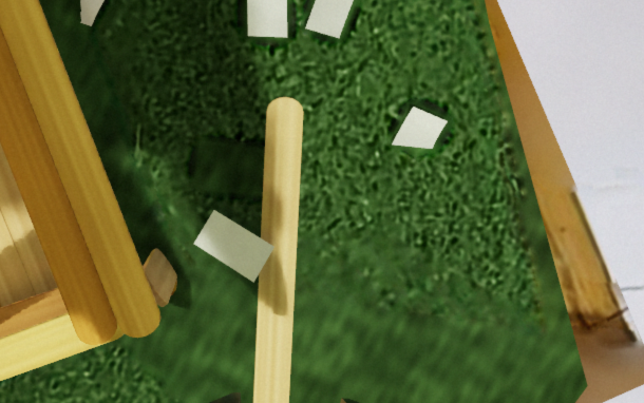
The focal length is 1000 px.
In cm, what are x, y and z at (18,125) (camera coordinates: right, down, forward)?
(-6.7, -1.7, 21.9)

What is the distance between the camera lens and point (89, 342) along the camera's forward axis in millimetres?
225

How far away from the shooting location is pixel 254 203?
0.263 m

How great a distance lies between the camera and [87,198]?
0.218 m

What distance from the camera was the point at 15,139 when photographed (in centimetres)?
21.9

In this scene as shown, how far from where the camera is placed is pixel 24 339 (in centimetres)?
23.1

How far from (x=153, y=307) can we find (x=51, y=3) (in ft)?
0.288

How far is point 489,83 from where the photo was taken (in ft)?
0.865

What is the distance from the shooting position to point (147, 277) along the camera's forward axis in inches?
8.83

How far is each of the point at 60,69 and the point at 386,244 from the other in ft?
0.323

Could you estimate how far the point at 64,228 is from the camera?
22.2 centimetres

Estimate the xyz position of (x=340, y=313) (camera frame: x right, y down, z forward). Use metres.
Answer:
(0.005, 0.030, 0.267)

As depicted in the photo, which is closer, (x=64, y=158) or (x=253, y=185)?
(x=64, y=158)

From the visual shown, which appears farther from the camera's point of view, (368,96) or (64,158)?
(368,96)

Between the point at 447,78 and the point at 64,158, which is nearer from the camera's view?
the point at 64,158

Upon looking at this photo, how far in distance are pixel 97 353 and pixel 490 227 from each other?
0.358 ft
